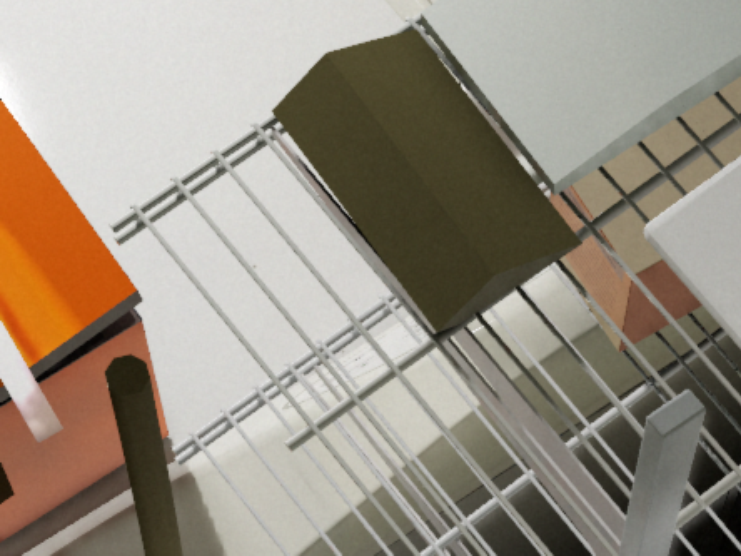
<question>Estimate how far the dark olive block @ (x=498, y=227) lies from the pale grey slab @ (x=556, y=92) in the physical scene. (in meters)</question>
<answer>I'd say 0.08 m.</answer>
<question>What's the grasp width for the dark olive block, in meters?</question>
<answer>0.09 m</answer>
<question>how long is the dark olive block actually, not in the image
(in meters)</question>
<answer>Best guess, 0.16 m.</answer>
